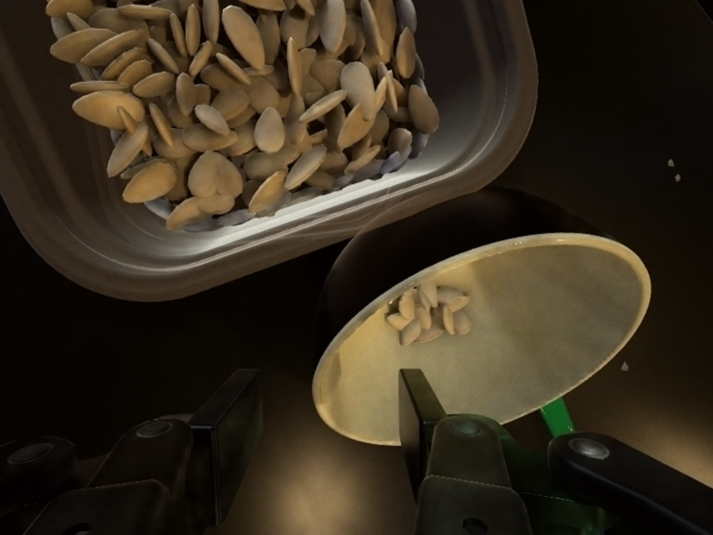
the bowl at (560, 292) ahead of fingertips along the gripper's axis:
3.3 centimeters
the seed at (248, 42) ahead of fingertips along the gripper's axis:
0.8 centimeters
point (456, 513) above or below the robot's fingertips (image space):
below
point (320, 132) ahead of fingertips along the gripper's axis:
2.2 centimeters
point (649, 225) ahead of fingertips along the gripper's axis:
9.4 centimeters
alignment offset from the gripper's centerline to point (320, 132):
left by 0.5 centimeters and up by 8.7 centimeters
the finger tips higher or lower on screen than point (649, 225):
lower
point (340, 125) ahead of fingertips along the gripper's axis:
1.7 centimeters
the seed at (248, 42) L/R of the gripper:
left
